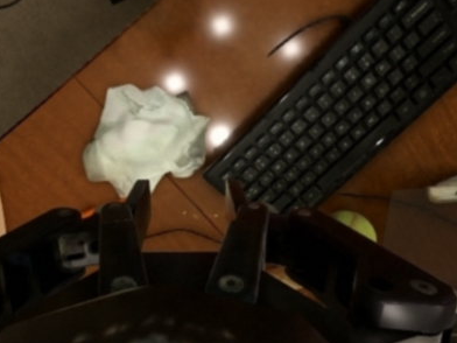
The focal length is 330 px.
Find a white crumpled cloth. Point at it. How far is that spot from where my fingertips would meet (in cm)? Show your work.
Where the fingertips would meet: pixel (188, 196), depth: about 18.0 cm
White crumpled cloth: pixel (159, 135), depth: about 38.0 cm
Ahead = object depth - fingertip depth = 38.0 - 18.0 = 20.0 cm
Right of the fingertips: about -3.8 cm
Down from the fingertips: about -4.6 cm
Straight-line distance = sqrt(ahead^2 + right^2 + down^2) = sqrt(20.0^2 + (-3.8)^2 + (-4.6)^2) = 20.9 cm
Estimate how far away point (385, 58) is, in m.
0.36
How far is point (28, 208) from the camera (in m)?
0.41
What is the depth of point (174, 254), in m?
0.10
